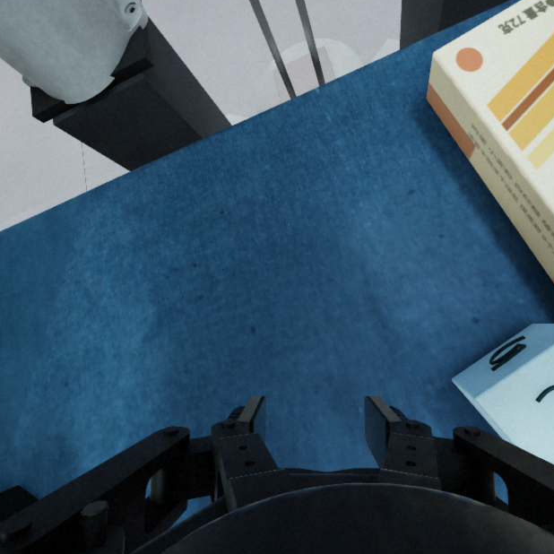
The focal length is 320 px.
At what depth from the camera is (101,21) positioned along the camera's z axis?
36.0 cm

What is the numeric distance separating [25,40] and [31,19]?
0.078 ft

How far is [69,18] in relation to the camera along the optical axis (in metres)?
0.340

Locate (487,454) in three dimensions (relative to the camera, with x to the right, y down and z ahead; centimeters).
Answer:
(6.2, 5.2, 8.8)

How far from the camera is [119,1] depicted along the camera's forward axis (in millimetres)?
396

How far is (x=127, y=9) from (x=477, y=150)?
0.431 meters

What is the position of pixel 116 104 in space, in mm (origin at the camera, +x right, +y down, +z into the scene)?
(-198, -218, 416)

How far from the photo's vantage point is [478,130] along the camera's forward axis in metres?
0.214

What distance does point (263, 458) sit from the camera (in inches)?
3.13

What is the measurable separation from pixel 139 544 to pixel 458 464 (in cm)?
9.6

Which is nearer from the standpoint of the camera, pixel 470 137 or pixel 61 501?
pixel 61 501

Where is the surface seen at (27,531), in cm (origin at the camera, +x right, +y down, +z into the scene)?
(-4.7, 4.8, 6.4)

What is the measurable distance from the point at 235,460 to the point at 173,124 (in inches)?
19.16

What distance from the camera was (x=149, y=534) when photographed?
0.296 ft

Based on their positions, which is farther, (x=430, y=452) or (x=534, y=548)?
(x=430, y=452)

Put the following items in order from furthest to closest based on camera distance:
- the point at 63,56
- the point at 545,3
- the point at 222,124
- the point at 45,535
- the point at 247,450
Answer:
the point at 222,124
the point at 63,56
the point at 545,3
the point at 247,450
the point at 45,535

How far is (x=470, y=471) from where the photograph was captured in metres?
0.096

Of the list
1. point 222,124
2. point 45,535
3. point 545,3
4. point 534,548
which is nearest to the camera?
point 534,548

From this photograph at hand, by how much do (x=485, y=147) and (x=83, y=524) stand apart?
0.282m

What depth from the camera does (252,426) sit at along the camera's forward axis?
12.1 centimetres

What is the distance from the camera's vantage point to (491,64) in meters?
0.206

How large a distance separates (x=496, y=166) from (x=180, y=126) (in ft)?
1.366
